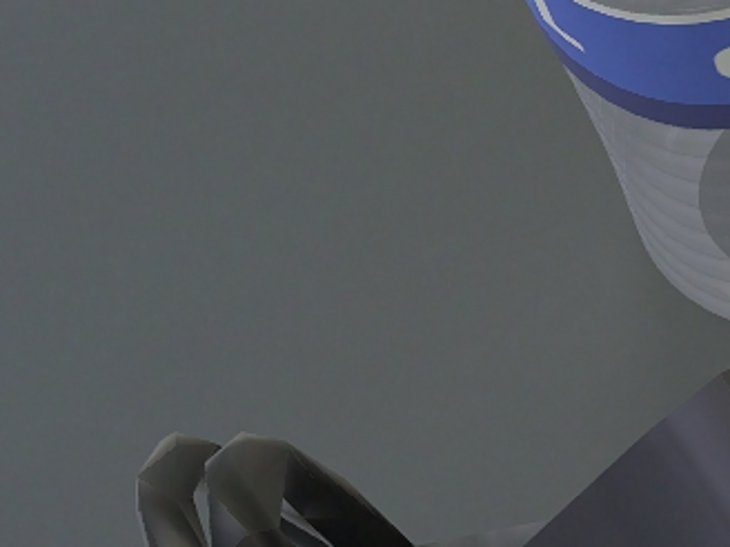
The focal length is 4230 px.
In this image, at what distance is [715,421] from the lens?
25.0 centimetres

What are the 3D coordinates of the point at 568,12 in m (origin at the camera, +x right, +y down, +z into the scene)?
(0.028, -0.036, 0.591)

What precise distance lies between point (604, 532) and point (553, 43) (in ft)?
1.22

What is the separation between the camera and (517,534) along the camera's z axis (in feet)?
0.89

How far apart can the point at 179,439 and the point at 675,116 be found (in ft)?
1.04

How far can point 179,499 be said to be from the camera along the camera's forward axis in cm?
28.9

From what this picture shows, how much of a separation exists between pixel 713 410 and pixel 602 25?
34.1 cm

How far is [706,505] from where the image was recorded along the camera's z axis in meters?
0.25

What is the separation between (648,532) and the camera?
252 mm

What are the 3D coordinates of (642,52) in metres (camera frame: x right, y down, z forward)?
(0.039, -0.031, 0.593)

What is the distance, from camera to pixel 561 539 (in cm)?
25.6

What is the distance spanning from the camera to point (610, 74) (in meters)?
0.61

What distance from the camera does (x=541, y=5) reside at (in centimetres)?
60.1

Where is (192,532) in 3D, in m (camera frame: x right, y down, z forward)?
(-0.012, 0.017, 0.285)

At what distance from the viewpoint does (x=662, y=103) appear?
2.010 ft
